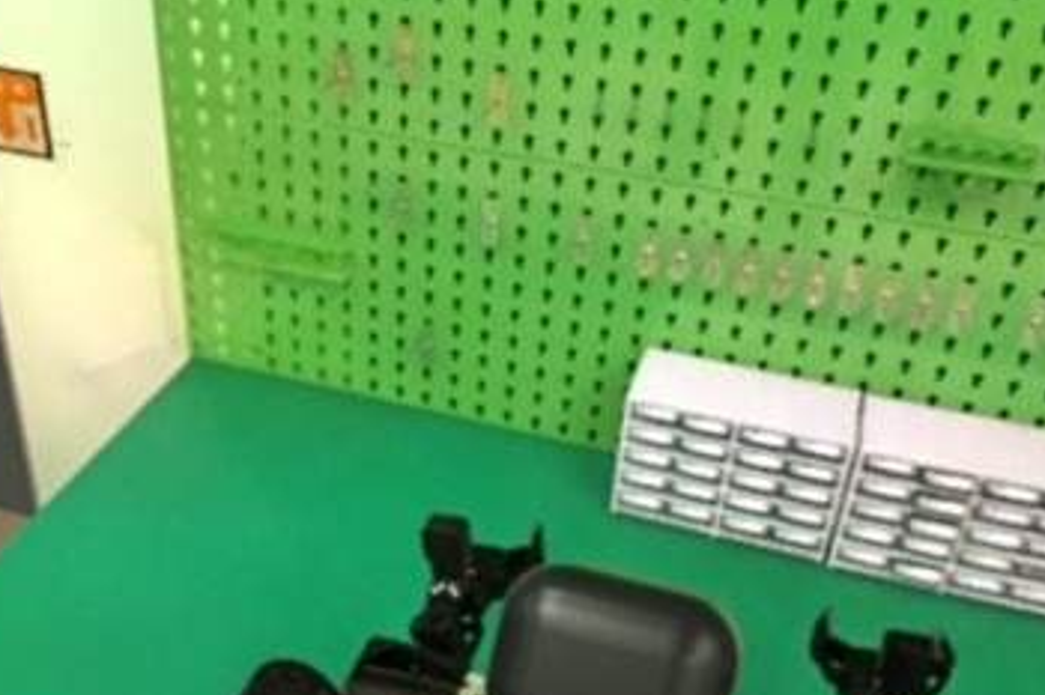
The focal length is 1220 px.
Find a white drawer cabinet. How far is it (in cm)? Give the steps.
Location: (983, 541)
Edges: (952, 593), (992, 420)
Size in pixels = sqrt((992 - 952)^2 + (593 - 420)^2) = 178 px
True size ≈ 26.0 cm
Depth = focal length * true size / size in pixels = 1220 * 26.0 / 178 = 178.2 cm
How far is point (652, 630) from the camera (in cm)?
71.8
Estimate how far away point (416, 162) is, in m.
1.906
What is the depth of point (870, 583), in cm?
182.3
